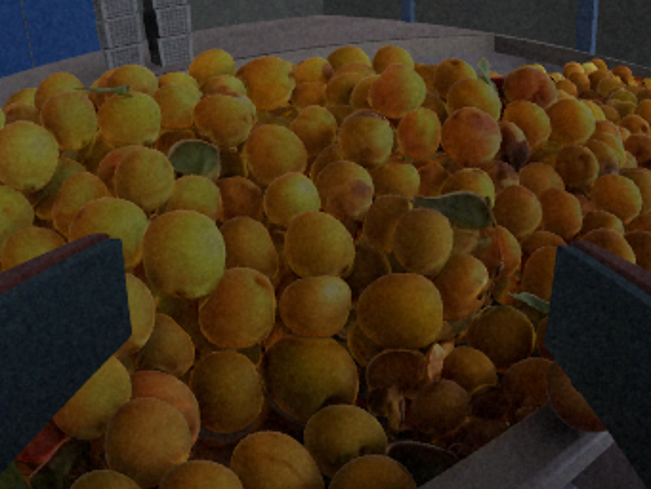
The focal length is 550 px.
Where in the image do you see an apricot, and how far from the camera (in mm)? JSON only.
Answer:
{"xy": [260, 461], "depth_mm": 194}

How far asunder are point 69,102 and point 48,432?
17.4cm

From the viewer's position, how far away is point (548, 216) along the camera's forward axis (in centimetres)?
32.2

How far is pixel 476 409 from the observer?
0.233 metres

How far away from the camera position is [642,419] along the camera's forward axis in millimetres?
57

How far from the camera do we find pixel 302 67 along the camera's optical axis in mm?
460

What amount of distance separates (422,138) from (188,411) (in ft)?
0.671

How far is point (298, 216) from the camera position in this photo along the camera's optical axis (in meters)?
0.272

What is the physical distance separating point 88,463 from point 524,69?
0.382 meters

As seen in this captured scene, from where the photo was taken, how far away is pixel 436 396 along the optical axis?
0.229 meters

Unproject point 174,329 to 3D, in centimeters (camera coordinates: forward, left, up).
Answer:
(24.1, 6.9, -3.8)

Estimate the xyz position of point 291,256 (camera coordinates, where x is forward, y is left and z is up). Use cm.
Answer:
(26.6, 1.7, -0.6)

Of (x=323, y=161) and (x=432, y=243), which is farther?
(x=323, y=161)

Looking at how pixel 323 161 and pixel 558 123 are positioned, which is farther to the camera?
pixel 558 123

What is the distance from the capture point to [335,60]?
48.6cm

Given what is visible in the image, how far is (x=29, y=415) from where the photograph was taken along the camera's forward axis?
0.206 ft

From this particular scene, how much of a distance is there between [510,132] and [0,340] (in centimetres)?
34.5
